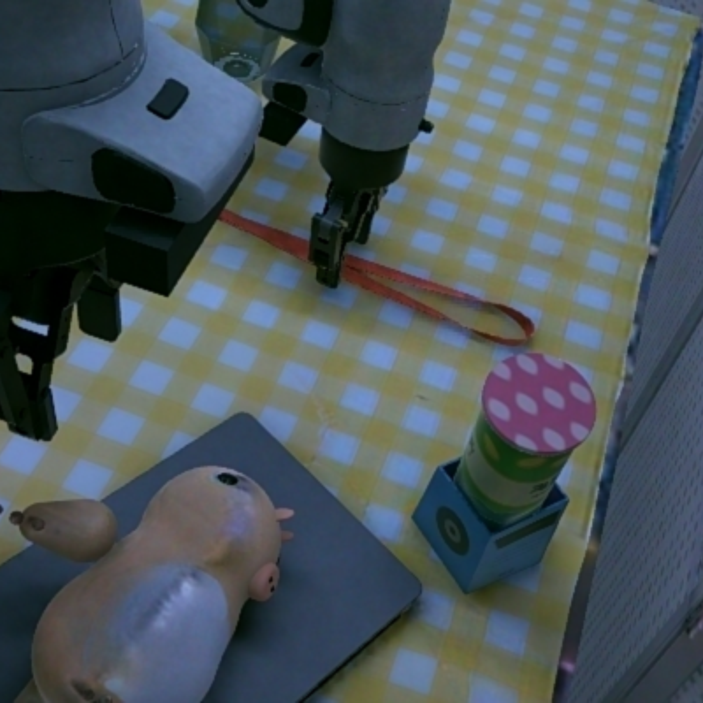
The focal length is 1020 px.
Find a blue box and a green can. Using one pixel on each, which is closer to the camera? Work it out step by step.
Blue box: pixel (471, 563), depth ≈ 74.3 cm
Green can: pixel (515, 491), depth ≈ 66.5 cm
Compare the depths: 66.5 < 74.3
Closer: green can
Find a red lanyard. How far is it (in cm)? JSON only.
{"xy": [373, 266], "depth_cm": 97.6}
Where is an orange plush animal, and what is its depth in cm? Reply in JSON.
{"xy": [166, 628], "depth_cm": 59.7}
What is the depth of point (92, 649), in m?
0.578
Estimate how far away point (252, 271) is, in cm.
94.9
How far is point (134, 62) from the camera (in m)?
0.375
